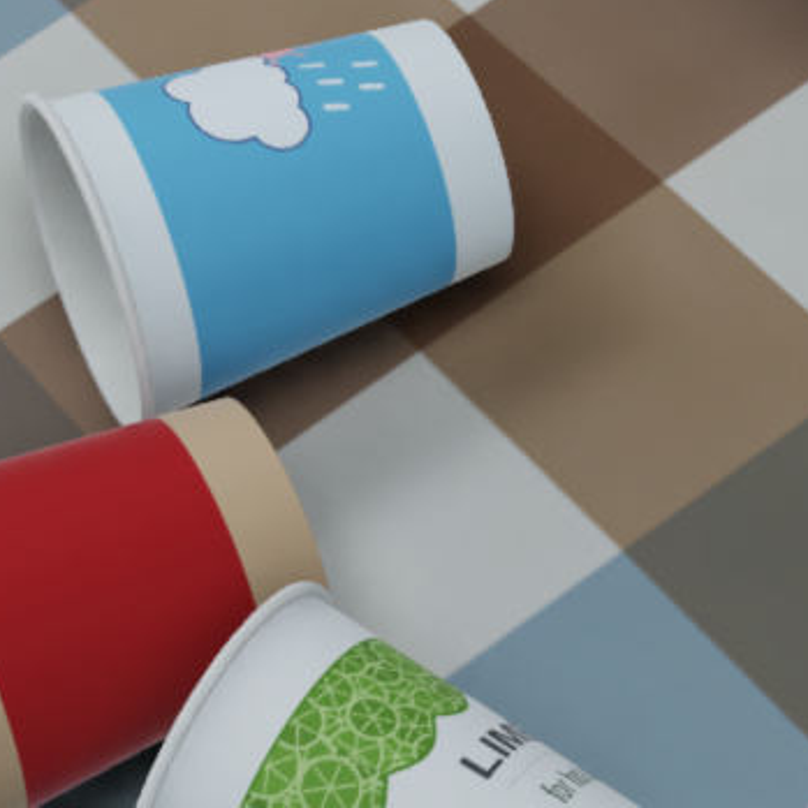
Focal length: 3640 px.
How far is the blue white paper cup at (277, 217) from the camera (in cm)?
70.8
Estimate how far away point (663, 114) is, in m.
0.758
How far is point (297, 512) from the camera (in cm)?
65.9
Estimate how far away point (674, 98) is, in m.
0.760
